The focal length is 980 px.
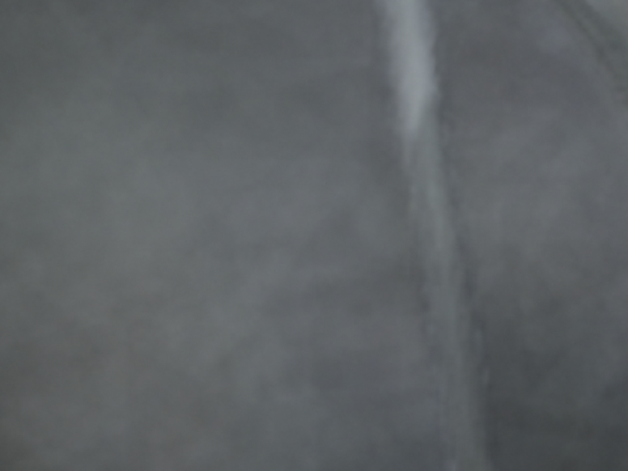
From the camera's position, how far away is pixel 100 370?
6.1 cm

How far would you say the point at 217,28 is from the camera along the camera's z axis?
0.206 ft

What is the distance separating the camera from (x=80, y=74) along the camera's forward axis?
0.06 metres

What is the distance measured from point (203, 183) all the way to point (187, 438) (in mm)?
16

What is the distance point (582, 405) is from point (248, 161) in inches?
1.23

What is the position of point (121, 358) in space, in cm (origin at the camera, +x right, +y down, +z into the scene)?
(-1.2, 0.8, 6.1)

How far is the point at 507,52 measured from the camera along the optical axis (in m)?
0.07

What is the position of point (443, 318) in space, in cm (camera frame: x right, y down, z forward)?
(0.9, 0.6, 6.8)

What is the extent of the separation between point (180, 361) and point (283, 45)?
0.02m

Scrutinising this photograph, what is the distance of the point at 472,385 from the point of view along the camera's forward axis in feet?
0.23

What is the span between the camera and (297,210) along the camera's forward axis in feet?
0.21

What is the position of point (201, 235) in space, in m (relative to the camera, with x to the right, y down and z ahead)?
(-0.007, 0.000, 0.063)

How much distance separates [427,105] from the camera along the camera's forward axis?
0.07 m

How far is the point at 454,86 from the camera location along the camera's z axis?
7.0cm

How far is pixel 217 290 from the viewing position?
63 millimetres
